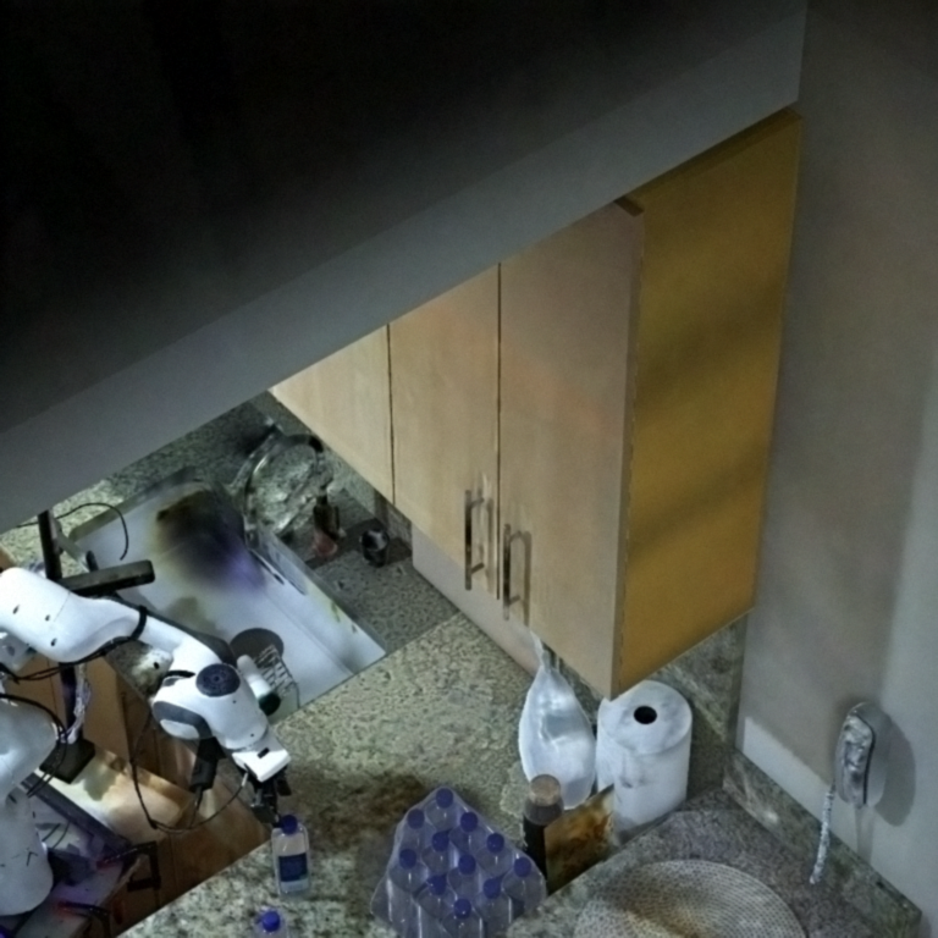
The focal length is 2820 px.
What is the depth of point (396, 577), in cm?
544.7
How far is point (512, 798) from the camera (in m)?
5.070
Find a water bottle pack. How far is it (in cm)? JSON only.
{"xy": [436, 854], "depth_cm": 476.2}
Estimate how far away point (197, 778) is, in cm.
465.3
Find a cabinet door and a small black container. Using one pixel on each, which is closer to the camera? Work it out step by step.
Cabinet door: at (544, 500), depth ≈ 432.2 cm
Small black container: at (370, 541), depth ≈ 547.6 cm
Compare the depths: 432.2 < 547.6
Answer: cabinet door
